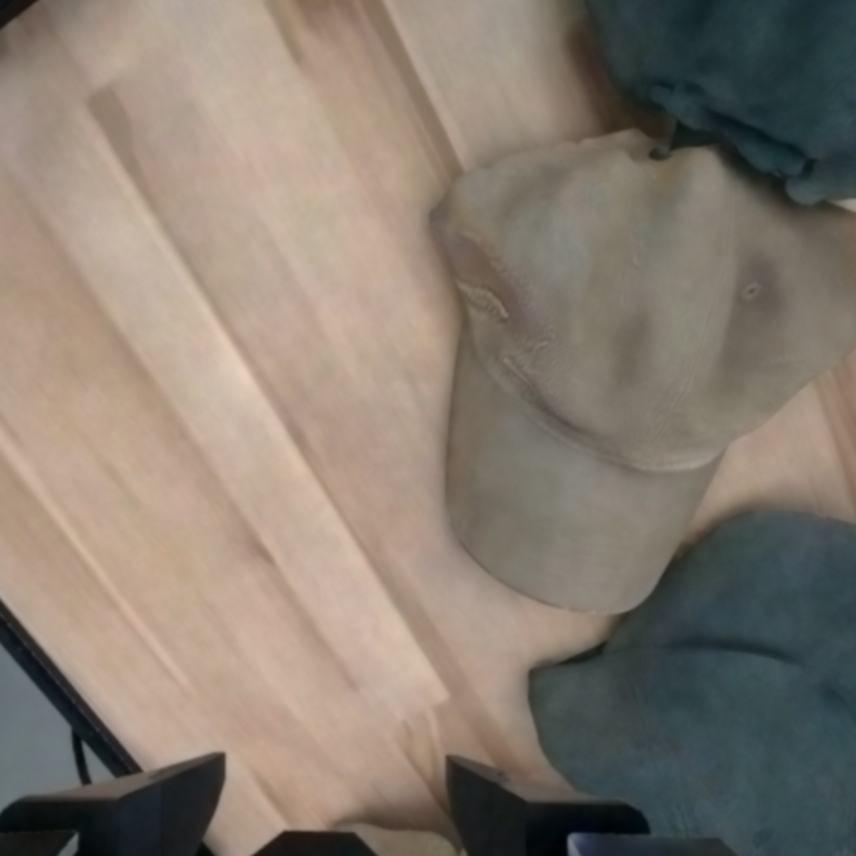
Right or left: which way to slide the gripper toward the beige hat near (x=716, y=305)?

I'm going with right.

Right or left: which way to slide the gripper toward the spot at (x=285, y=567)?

I'm going with left.

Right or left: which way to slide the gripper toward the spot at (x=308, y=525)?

I'm going with left.

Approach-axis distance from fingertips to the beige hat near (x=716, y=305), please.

Close to 0.8 cm.

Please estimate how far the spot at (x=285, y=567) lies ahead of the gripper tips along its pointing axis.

That'd be 10.6 cm.

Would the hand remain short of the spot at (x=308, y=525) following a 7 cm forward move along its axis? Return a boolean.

True

